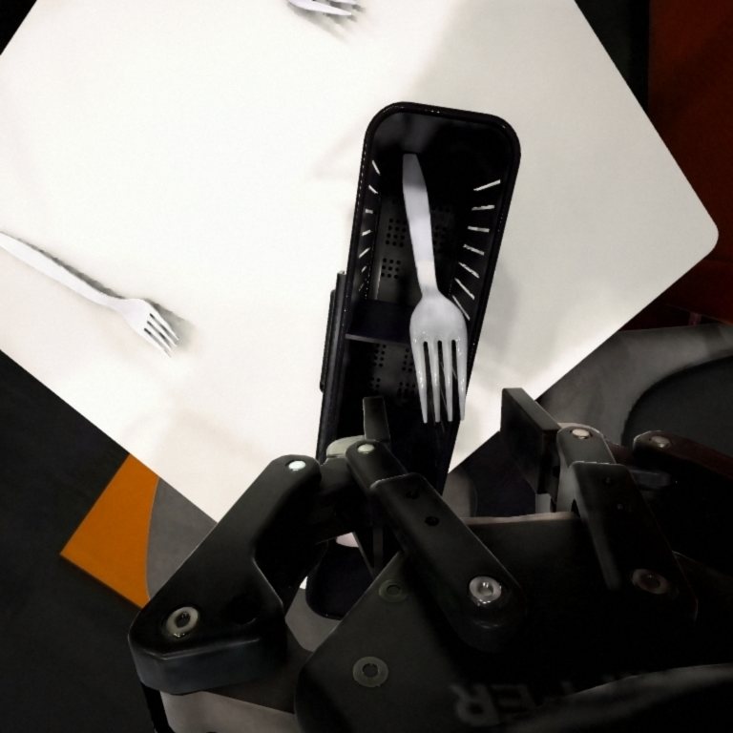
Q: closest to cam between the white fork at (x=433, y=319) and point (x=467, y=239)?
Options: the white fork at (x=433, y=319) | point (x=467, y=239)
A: the white fork at (x=433, y=319)
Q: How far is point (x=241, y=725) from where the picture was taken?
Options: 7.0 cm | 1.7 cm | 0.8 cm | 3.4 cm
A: 7.0 cm
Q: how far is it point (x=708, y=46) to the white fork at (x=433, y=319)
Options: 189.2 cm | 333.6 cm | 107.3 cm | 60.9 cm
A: 60.9 cm
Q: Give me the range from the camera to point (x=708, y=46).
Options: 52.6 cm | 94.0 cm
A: 52.6 cm
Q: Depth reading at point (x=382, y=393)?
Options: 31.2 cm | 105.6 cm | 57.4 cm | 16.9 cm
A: 31.2 cm
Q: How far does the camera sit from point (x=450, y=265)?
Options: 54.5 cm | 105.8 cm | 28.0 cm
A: 28.0 cm
